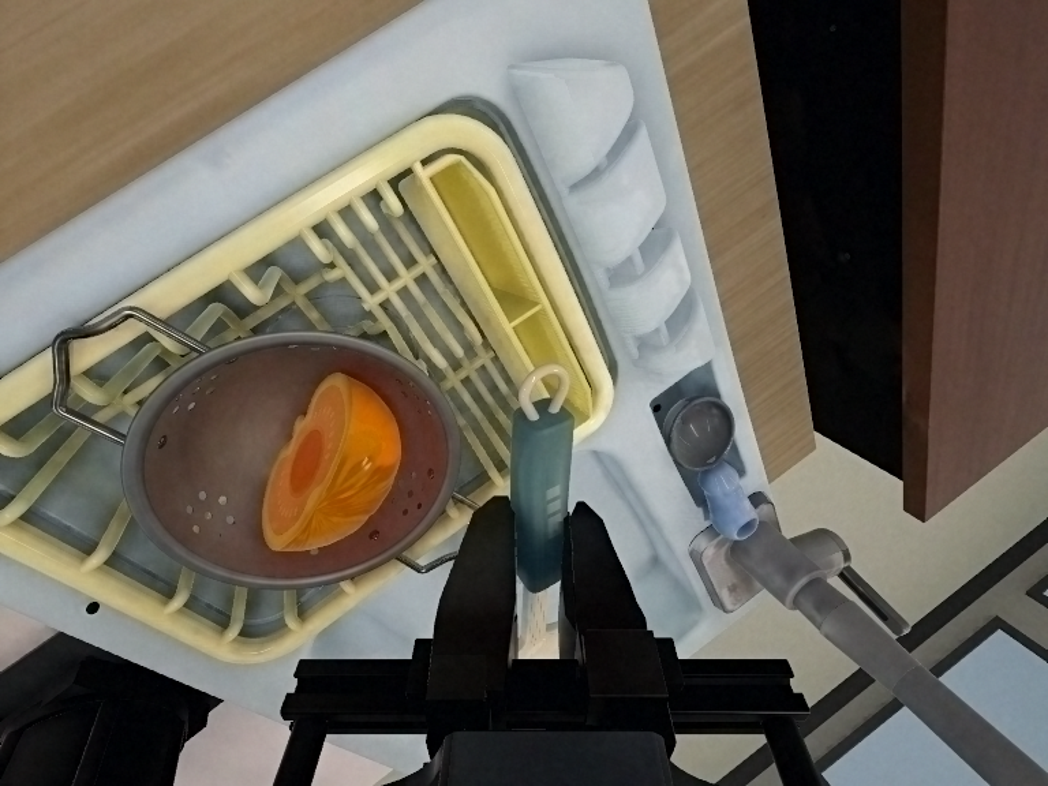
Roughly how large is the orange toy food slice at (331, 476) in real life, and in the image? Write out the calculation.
True size ≈ 5.6 cm
Endpoints: (293, 551), (375, 393)
Size in the image = √((375 - 293)² + (551 - 393)²) = 178 px
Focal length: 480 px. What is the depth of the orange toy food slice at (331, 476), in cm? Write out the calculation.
Distance = focal length × true size / size in the image = 480 × 5.6 / 178 = 15.1 cm
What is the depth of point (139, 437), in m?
0.133
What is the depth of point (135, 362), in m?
0.155
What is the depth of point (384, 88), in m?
0.129
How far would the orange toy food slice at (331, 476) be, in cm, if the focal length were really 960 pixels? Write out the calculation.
Distance = focal length × true size / size in the image = 960 × 5.6 / 178 = 30.2 cm
